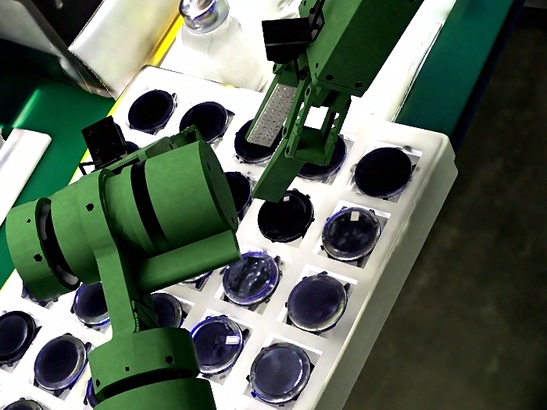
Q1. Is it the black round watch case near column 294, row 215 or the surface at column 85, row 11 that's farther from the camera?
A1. The surface at column 85, row 11 is further.

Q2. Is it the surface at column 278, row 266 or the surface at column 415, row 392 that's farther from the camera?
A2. The surface at column 415, row 392 is further.

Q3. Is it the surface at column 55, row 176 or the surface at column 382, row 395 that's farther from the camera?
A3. The surface at column 382, row 395 is further.

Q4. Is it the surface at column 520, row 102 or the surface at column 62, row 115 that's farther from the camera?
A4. The surface at column 520, row 102 is further.

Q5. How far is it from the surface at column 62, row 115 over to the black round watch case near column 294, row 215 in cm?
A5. I get 37.4 centimeters.

